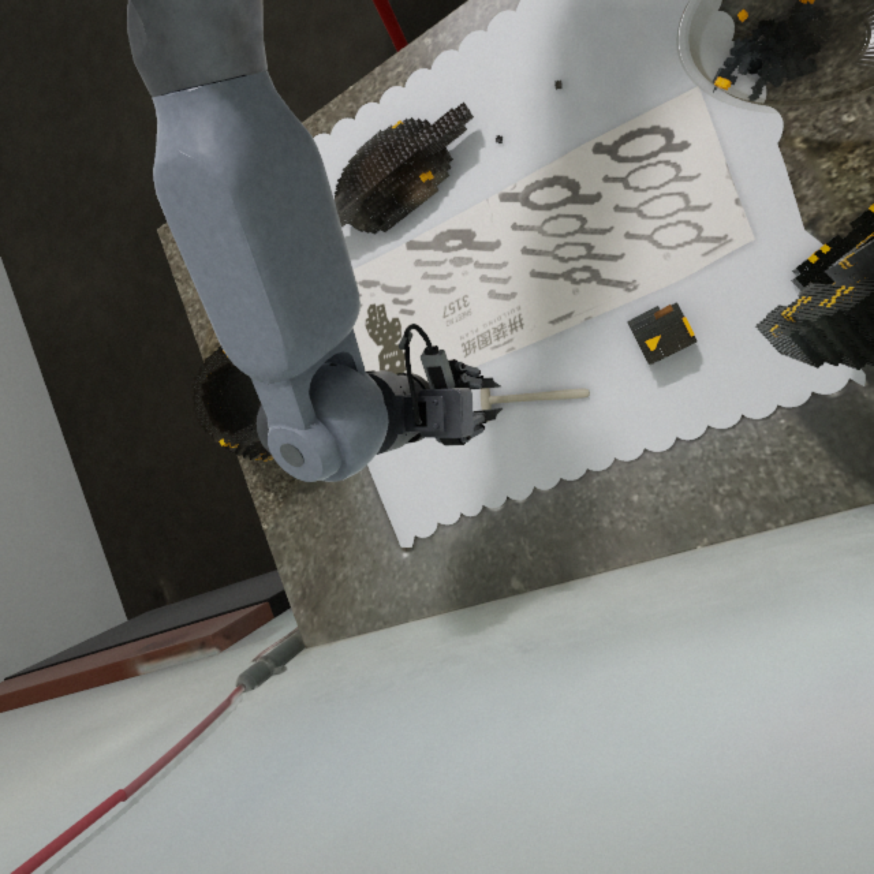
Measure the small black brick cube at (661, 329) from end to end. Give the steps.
Real size ≈ 5.8 cm
Endpoints: (651, 308), (673, 353)
Size in pixels = √((673 - 651)² + (353 - 308)²) = 50 px
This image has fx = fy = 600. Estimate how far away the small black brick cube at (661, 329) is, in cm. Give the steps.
Depth = focal length · real size / size in pixels = 600 · 5.8 / 50 = 69.6 cm
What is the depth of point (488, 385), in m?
0.701
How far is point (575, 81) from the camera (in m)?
0.697
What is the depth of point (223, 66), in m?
0.330
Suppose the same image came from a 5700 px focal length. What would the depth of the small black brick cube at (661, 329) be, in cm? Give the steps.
Depth = focal length · real size / size in pixels = 5700 · 5.8 / 50 = 661.2 cm
